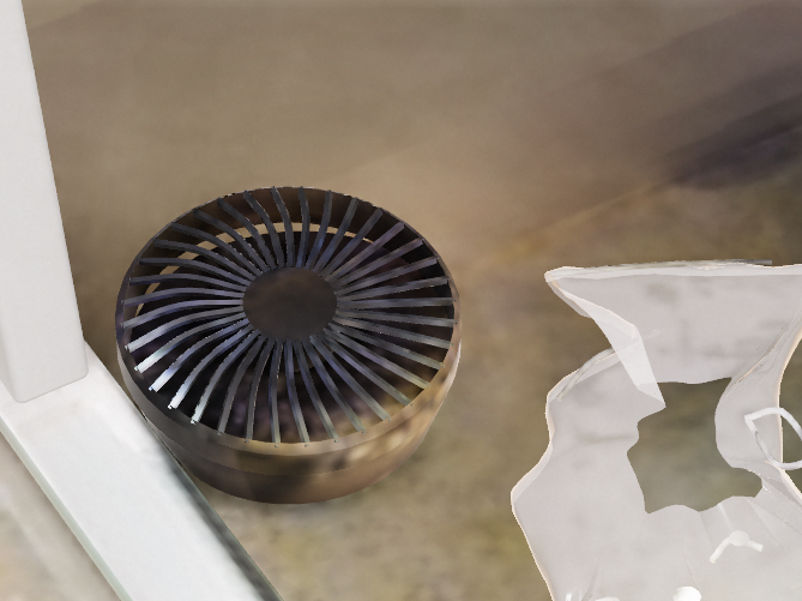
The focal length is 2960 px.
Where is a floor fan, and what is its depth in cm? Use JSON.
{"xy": [351, 354], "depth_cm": 178.6}
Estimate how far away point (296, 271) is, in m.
1.78
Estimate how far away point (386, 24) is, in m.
2.09
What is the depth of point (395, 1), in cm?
211.1
